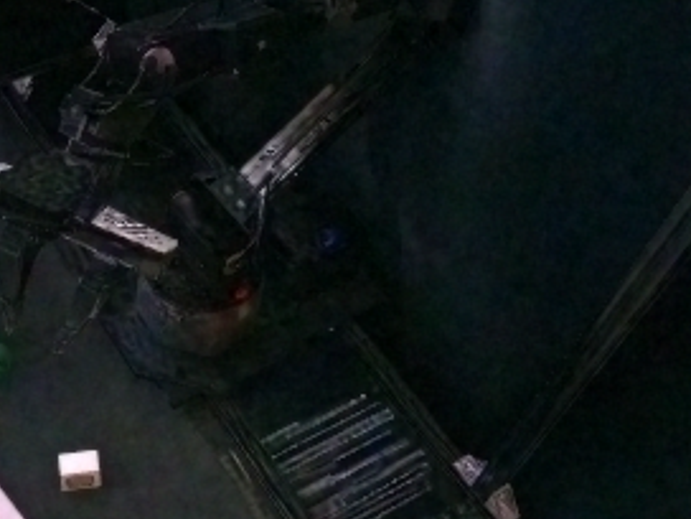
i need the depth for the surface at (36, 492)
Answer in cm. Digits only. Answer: 81
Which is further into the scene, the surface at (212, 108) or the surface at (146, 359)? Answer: surface at (212, 108)
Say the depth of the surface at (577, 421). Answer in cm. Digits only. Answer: 79
